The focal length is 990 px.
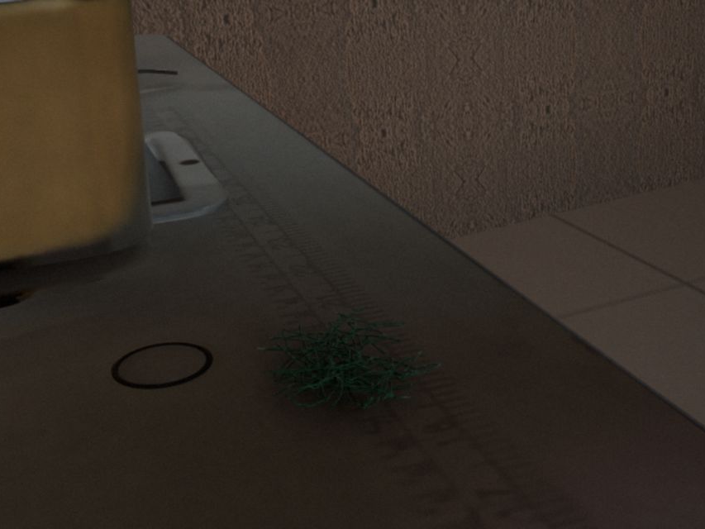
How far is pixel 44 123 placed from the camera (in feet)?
0.863

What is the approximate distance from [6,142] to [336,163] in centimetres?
16.2

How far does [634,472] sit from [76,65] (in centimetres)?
17.2

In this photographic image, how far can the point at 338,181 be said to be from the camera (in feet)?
1.228

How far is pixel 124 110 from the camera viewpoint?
276 mm

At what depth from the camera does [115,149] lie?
0.906 ft

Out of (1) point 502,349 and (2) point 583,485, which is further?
(1) point 502,349

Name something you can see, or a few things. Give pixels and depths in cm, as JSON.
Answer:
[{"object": "green loose thread clippings", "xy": [344, 371], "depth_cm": 21.0}, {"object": "thin black ring", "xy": [162, 367], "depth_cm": 23.6}]

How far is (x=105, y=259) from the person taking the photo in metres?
0.308

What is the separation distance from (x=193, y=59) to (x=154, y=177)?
0.832 ft

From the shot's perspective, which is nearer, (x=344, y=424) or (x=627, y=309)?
(x=344, y=424)

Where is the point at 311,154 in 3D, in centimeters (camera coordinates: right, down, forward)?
(-1.7, -4.6, 41.4)

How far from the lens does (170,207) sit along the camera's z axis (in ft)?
1.146

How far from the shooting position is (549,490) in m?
0.181

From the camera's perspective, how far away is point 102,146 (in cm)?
27.3

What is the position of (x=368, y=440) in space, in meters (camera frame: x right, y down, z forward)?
(0.003, 0.036, 0.200)

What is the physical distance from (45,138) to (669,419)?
0.565 ft

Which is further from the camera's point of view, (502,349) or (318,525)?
(502,349)
